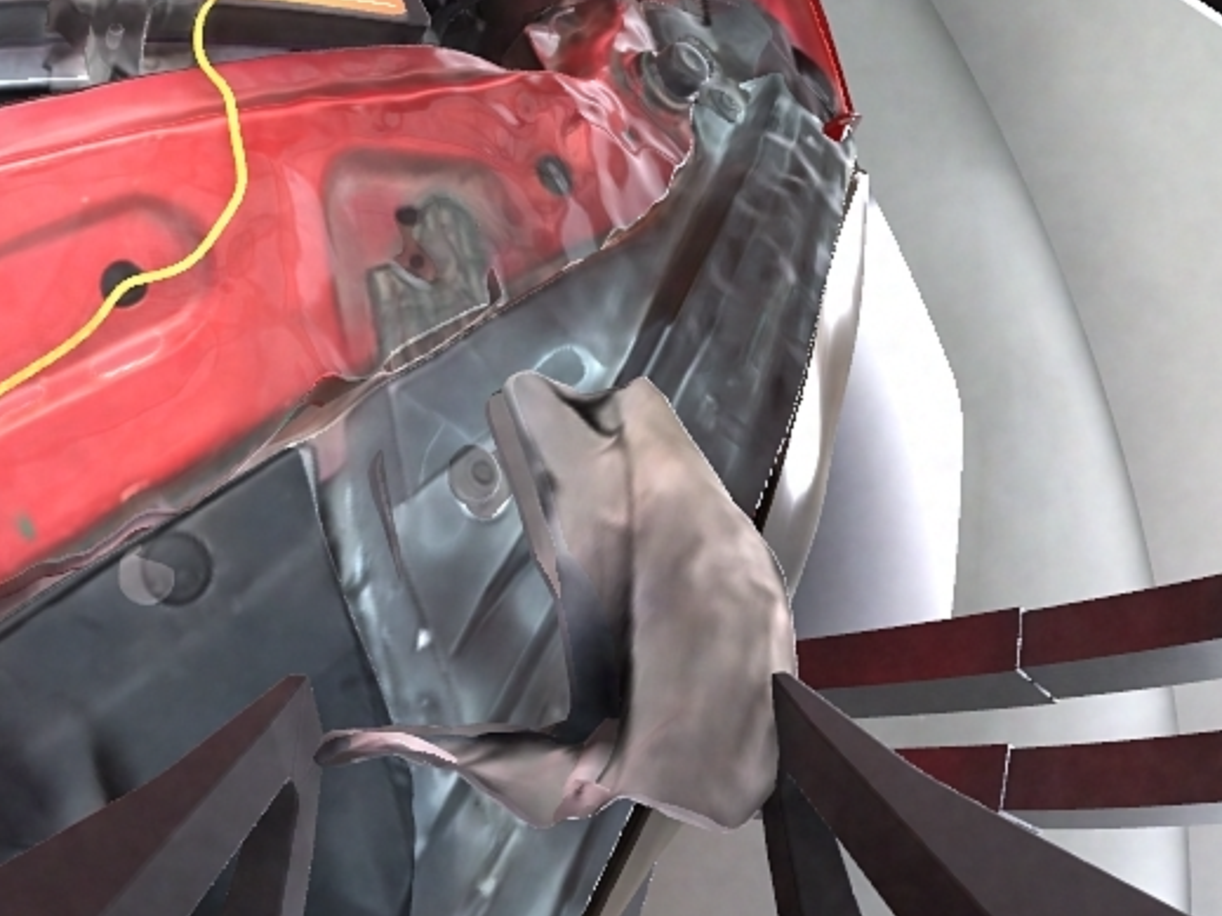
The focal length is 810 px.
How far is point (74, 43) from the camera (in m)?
0.200
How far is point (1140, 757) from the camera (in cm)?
35.1
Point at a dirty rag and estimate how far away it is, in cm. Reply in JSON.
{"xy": [698, 651], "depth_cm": 10.2}
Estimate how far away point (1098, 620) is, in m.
0.416
